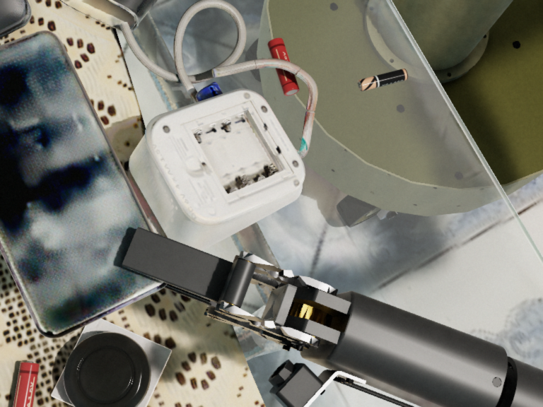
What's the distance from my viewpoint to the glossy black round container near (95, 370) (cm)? 56.2cm.
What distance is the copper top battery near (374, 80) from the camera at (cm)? 66.5cm.
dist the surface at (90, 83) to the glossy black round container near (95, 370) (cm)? 24.0cm.
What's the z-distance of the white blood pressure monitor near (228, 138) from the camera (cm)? 60.6cm.
